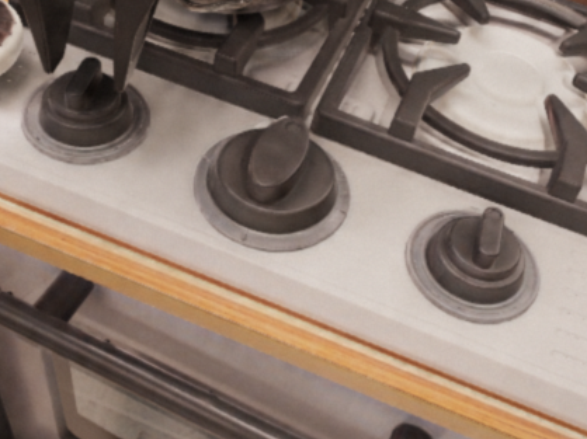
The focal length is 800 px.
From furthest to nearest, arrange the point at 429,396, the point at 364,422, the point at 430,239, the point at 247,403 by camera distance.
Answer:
the point at 247,403 → the point at 364,422 → the point at 430,239 → the point at 429,396

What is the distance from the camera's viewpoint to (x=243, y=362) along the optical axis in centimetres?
34.0

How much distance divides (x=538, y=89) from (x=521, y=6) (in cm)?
6.7

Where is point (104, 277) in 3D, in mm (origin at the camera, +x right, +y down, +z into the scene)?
(-68, 21, 287)

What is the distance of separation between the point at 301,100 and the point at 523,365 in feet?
0.433

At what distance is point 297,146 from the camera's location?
0.944 ft

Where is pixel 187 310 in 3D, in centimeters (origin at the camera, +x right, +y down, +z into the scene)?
(-3.8, 3.3, 28.3)

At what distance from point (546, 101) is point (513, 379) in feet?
0.403

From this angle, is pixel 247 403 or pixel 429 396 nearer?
pixel 429 396

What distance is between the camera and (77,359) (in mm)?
326

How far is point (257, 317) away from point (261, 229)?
3.1 cm

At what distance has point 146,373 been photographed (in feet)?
1.047

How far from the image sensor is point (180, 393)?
1.033 feet

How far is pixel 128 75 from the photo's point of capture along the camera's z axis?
0.928 ft

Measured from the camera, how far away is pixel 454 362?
272 mm

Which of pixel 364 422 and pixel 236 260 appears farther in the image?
pixel 364 422

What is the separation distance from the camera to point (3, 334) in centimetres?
44.5
